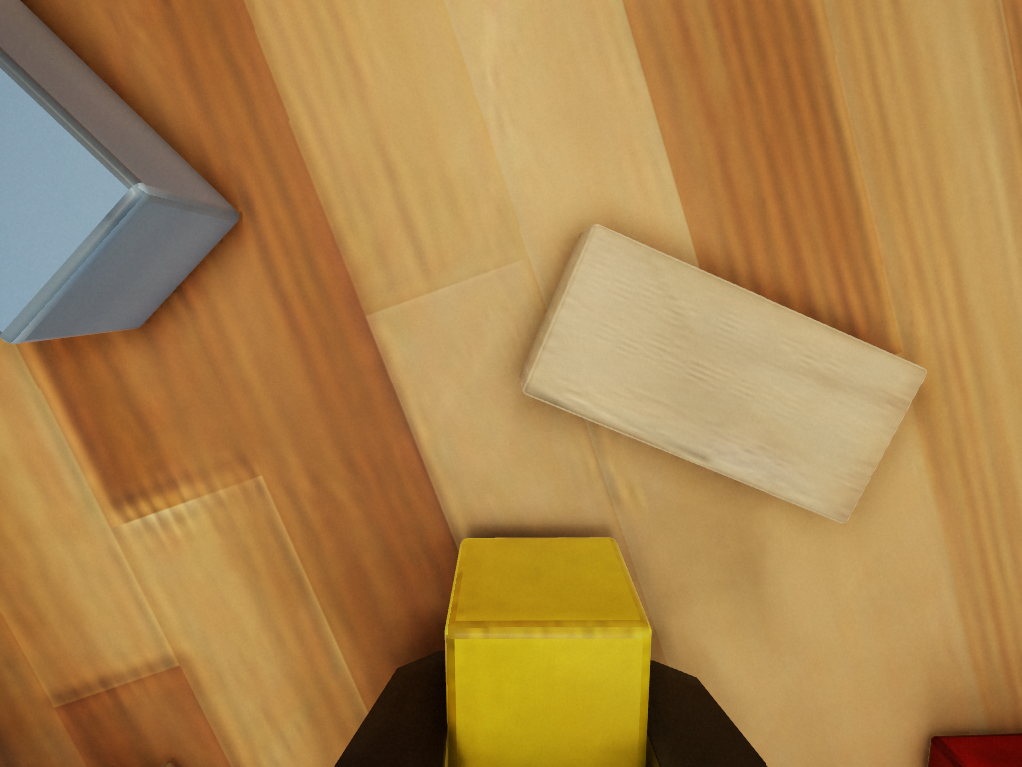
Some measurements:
[INFO] physical length of the rectangular wooden block at (790, 388): 6 cm
[INFO] gripper opening for the rectangular wooden block at (790, 388): 3 cm
[INFO] the rectangular wooden block at (790, 388) depth from viewpoint: 9 cm
